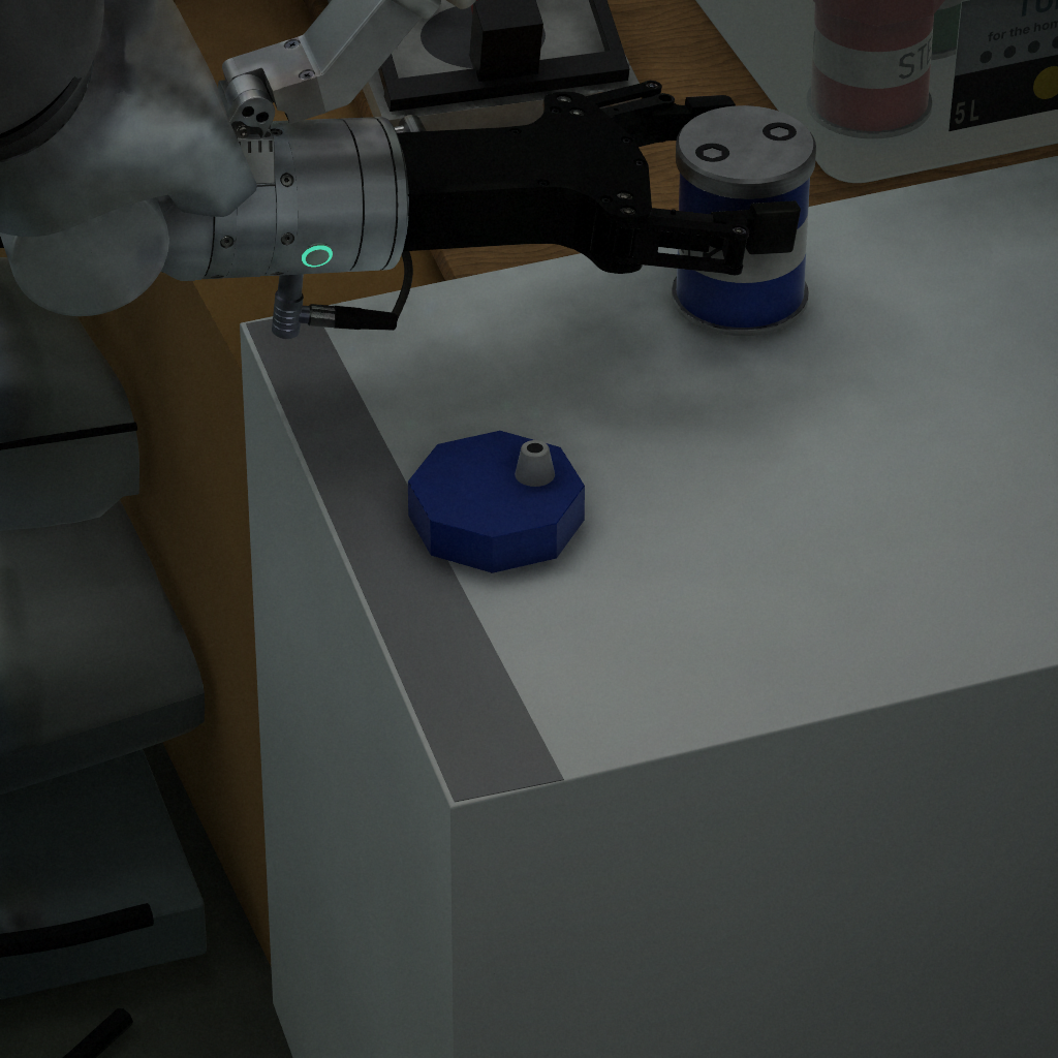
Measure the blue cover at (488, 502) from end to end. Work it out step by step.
Physical span: about 6.4 cm
Endpoints: (411, 520), (582, 482)
Apparent span = sqrt((582 - 411)^2 + (520 - 482)^2) = 175 px
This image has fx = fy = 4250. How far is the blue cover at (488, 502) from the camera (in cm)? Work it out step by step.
Distance = focal length * physical span / apparent span = 4250 * 6.4 / 175 = 155.4 cm
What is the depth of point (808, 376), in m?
1.625
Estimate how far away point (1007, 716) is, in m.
1.497
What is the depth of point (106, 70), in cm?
138.9
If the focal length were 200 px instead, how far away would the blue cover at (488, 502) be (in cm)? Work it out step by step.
Distance = focal length * physical span / apparent span = 200 * 6.4 / 175 = 7.3 cm
